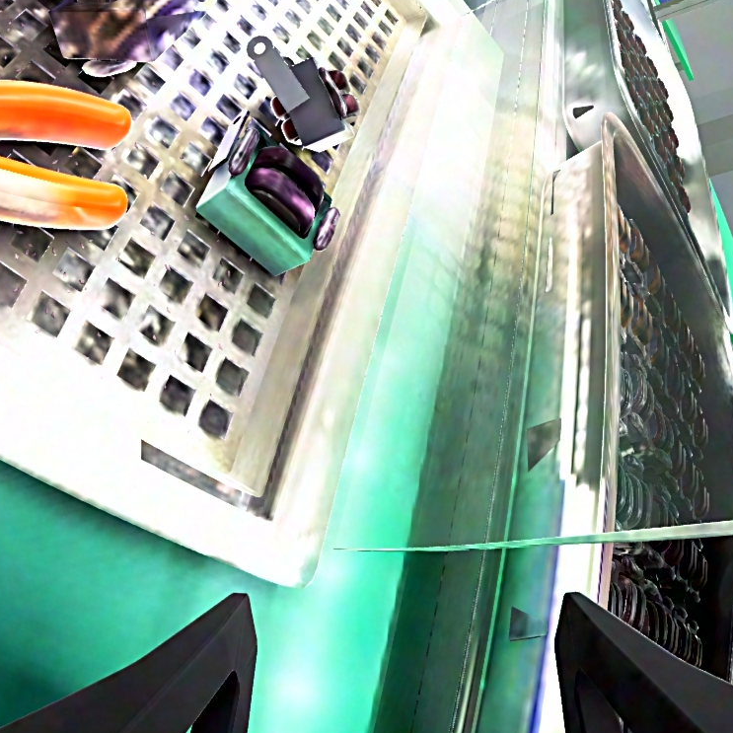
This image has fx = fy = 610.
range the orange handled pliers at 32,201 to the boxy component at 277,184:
8.5cm
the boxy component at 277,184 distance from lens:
20.5cm
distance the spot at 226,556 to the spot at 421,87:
28.0cm
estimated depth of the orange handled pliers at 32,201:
15.2cm
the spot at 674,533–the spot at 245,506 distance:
14.9cm
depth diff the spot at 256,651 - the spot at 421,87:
-22.6cm
